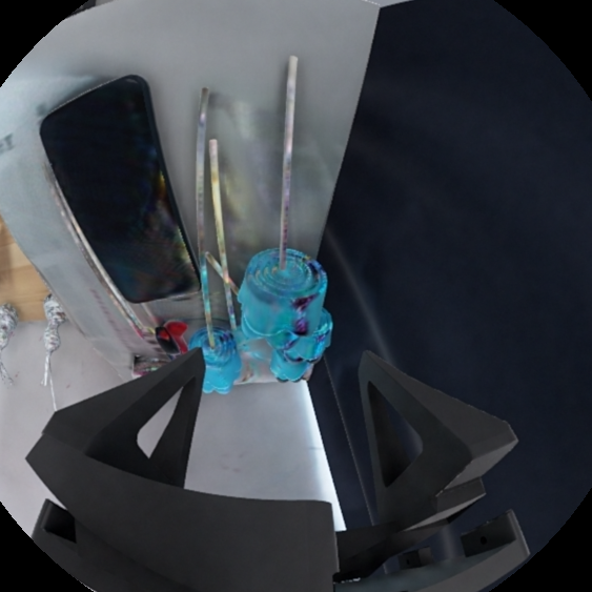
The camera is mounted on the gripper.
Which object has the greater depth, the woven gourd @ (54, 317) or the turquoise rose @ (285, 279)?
the woven gourd
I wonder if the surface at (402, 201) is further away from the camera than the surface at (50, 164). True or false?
true
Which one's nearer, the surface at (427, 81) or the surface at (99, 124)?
the surface at (99, 124)
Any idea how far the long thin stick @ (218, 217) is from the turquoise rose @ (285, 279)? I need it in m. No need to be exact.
about 0.06 m
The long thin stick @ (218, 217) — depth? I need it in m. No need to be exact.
about 0.14 m
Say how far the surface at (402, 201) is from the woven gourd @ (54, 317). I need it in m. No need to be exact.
about 0.56 m
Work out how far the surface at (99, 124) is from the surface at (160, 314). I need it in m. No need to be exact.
about 0.17 m
